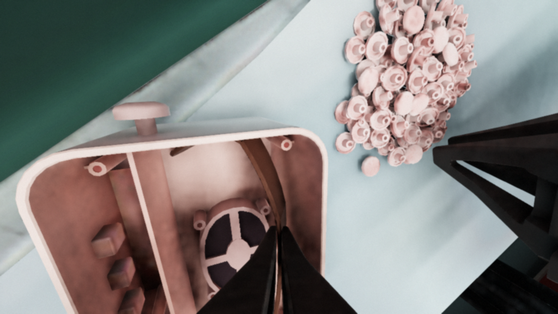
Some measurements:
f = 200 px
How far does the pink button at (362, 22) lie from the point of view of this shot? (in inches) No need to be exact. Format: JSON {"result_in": 5}
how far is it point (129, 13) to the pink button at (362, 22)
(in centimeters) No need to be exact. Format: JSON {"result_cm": 13}
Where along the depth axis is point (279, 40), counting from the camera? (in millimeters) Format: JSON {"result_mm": 116}
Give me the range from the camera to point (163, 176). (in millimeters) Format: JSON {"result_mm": 106}
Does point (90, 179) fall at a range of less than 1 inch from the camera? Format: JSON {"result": false}
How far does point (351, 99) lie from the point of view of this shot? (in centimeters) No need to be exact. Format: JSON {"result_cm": 13}
